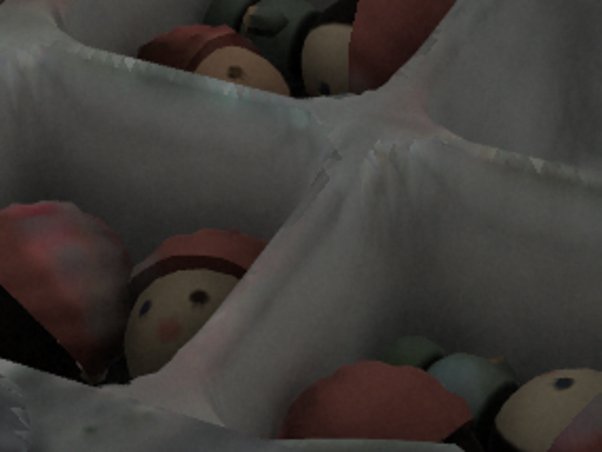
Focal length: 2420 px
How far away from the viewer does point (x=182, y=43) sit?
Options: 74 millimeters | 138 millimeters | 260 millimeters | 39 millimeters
260 millimeters
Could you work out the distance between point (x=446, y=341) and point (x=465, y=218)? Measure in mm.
14 millimeters
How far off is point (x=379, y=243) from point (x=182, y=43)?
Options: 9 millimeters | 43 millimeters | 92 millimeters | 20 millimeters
43 millimeters
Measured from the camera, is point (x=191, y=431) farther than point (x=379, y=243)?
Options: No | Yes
No
